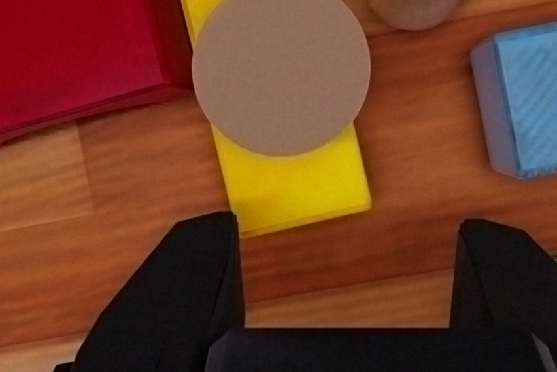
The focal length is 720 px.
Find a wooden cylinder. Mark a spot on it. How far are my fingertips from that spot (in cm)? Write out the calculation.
Where the fingertips would meet: pixel (348, 266), depth ~ 13.2 cm
Wooden cylinder: pixel (284, 80), depth ~ 11.5 cm
Ahead = object depth - fingertip depth = 11.5 - 13.2 = -1.7 cm
Right of the fingertips ~ -1.1 cm
Down from the fingertips ~ -3.2 cm
Distance = sqrt(ahead**2 + right**2 + down**2) = sqrt((-1.7)**2 + (-1.1)**2 + (-3.2)**2) = 3.8 cm
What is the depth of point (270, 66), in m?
0.12
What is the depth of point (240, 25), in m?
0.12
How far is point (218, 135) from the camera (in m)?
0.15
